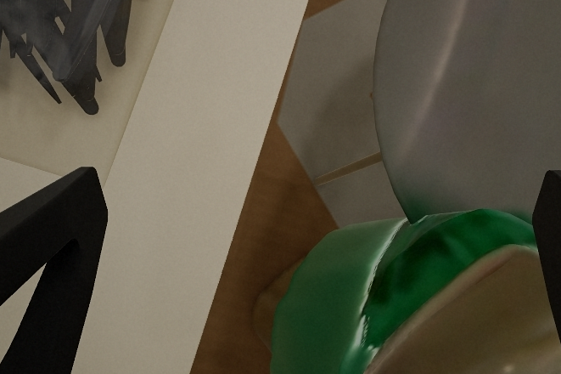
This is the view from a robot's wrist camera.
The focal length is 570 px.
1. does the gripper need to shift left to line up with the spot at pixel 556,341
Nope
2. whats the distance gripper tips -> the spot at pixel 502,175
The fingertips are 41.9 centimeters from the spot at pixel 502,175.
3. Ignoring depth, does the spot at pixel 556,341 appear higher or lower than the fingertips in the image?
The spot at pixel 556,341 is lower in the image.
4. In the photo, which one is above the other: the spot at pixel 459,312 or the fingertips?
In the photo, the fingertips are above the spot at pixel 459,312.
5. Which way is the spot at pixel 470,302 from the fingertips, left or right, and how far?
About 9.8 centimeters to the right, I think.
